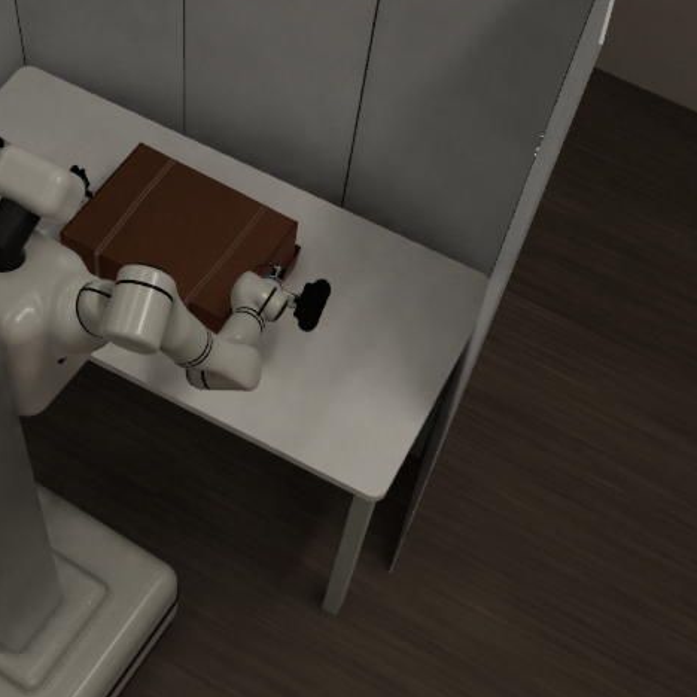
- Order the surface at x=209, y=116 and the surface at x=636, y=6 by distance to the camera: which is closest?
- the surface at x=209, y=116
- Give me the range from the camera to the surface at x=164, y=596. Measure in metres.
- 2.56 metres
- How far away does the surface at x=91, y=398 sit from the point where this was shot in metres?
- 3.11 metres
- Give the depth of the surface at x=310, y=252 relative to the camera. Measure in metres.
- 2.52 metres
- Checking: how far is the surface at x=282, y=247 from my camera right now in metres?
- 2.36 metres
